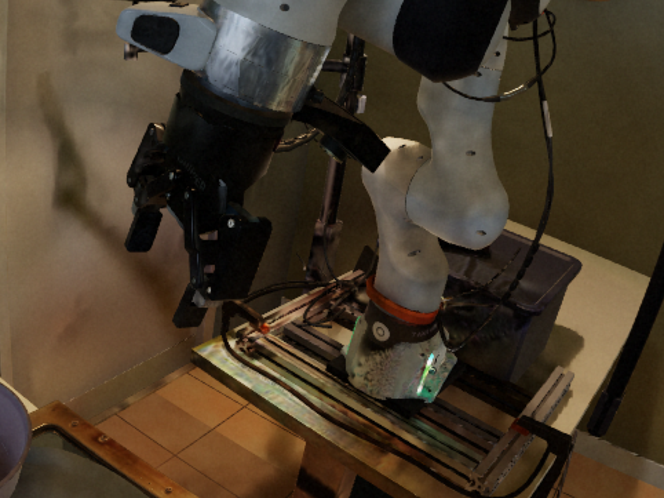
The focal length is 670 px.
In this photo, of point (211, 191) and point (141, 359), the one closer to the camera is point (211, 191).
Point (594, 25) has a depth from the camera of 192.4cm.
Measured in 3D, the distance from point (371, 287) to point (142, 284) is 116.2cm.
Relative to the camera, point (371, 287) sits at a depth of 102.7cm.
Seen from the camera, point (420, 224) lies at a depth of 95.4cm.
